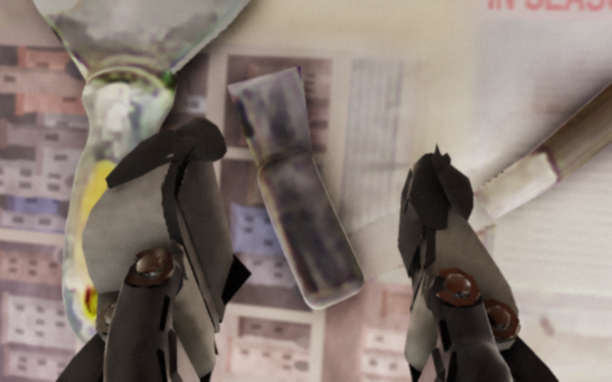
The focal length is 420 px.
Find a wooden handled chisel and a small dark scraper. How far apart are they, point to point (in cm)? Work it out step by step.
Wooden handled chisel: pixel (500, 192), depth: about 16.3 cm
Small dark scraper: pixel (293, 222), depth: about 16.5 cm
Gap across the image: about 8.1 cm
Depth gap = 16.5 - 16.3 = 0.2 cm
Distance = sqrt(gap across the image^2 + depth gap^2) = sqrt(8.1^2 + 0.2^2) = 8.1 cm
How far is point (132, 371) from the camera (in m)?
0.065
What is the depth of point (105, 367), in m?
0.067
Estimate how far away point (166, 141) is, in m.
0.096
